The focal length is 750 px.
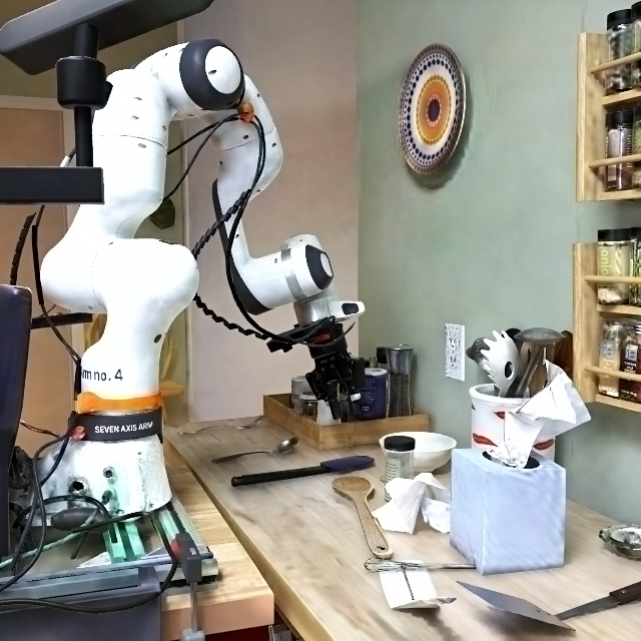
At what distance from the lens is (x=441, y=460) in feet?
4.495

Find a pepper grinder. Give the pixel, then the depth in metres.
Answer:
[405, 353], 1.646 metres

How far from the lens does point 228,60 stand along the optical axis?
1107mm

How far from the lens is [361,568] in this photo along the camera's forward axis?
0.988 m

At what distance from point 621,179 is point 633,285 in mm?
147

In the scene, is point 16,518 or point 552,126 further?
point 552,126

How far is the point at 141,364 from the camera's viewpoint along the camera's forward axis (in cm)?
107.1

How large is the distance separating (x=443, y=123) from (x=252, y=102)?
0.460 m

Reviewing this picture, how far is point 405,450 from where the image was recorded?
1.197 meters

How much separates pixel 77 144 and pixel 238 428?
1.275 metres

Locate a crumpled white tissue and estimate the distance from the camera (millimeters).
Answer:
(403, 498), 1065 millimeters

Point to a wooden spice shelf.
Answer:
(589,369)

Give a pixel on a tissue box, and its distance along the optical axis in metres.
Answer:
[519, 503], 0.968 metres

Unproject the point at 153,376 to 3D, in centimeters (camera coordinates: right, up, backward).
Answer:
(-24.2, -8.1, -109.5)

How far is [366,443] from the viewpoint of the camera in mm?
1595

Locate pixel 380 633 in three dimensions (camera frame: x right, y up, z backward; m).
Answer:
(0.065, -0.341, -0.822)

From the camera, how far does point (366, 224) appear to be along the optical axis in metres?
1.911

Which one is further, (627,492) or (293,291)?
(293,291)

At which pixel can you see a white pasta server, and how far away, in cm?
(508, 354), 114.7 cm

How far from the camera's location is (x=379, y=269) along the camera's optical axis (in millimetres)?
1857

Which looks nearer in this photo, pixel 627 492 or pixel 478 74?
pixel 627 492

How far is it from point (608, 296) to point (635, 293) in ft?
0.141
